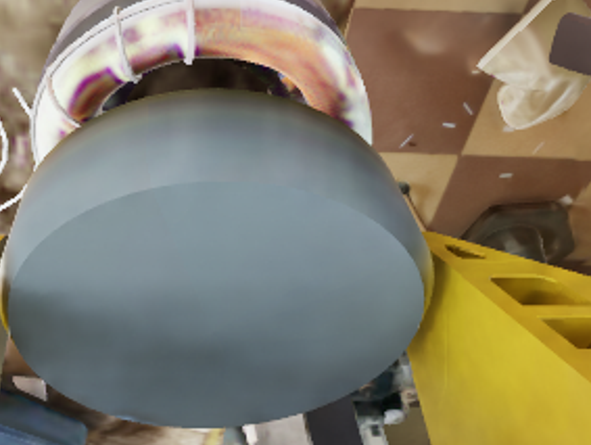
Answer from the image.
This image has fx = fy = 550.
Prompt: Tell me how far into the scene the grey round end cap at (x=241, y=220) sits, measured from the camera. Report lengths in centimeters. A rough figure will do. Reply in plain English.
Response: I'd say 8 cm.

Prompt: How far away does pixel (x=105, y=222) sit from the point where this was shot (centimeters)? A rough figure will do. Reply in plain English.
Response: 8 cm from the camera.

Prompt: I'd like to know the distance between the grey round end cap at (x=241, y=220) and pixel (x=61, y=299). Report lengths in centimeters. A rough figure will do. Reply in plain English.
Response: Just about 4 cm.

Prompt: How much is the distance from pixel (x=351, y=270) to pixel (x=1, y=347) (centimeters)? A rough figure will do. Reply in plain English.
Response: ~7 cm

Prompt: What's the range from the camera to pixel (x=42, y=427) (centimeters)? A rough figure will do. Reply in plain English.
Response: I'd estimate 27 cm.

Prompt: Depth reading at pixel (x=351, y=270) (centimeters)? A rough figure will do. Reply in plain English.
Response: Maybe 10 cm.

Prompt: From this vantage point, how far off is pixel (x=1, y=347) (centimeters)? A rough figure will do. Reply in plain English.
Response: Around 10 cm.

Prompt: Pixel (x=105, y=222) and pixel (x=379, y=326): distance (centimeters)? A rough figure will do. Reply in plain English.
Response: Looks like 5 cm.

